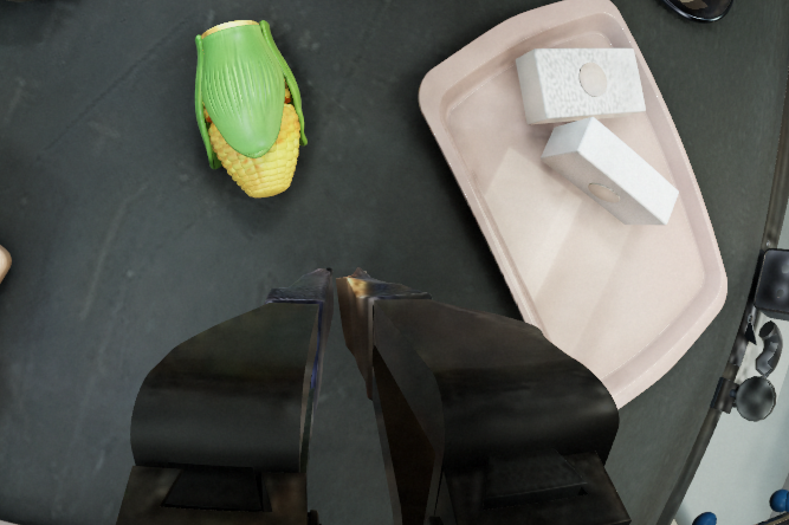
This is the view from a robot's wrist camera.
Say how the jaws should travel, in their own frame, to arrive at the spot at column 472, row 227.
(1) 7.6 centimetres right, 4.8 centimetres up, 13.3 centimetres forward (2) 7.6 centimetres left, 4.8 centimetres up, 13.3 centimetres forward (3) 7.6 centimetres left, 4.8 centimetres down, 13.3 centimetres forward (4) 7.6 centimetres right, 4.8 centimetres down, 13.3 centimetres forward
4
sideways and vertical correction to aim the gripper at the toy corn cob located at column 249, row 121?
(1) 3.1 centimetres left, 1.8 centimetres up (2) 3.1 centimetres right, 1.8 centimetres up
1
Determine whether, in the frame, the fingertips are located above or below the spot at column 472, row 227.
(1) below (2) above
1
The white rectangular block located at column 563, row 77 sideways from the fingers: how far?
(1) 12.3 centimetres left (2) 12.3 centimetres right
2
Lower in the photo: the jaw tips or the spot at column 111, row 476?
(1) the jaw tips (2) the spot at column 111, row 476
2
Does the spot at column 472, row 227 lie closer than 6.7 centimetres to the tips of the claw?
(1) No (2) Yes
1
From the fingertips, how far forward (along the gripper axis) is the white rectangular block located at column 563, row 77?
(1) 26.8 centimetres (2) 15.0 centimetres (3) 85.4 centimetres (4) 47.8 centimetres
2
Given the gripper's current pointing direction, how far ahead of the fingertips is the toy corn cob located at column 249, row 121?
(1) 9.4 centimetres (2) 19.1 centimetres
1
